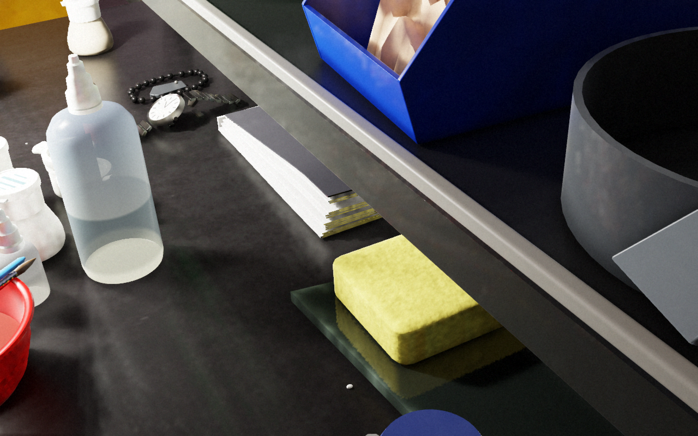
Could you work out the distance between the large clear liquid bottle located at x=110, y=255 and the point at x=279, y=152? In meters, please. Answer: 0.166
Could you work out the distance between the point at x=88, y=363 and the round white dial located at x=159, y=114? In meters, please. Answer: 0.314
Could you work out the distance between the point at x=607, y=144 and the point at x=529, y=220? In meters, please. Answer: 0.051
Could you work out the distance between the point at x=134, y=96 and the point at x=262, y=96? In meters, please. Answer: 0.363
